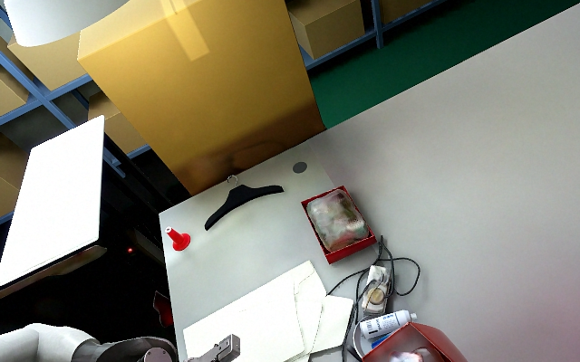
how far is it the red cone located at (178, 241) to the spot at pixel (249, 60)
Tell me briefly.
They're about 63.6 cm apart.
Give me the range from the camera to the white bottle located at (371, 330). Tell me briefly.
Close to 85.3 cm.
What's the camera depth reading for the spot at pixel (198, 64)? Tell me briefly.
106.5 cm.
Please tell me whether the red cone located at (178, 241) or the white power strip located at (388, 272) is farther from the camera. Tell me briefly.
That's the red cone.
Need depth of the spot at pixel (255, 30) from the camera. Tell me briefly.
About 105.6 cm.
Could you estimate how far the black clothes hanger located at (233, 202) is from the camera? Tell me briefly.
Roughly 127.4 cm.
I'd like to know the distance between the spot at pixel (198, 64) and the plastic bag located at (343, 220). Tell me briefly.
Close to 62.1 cm.
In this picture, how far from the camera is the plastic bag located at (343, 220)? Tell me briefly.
The depth is 103.2 cm.
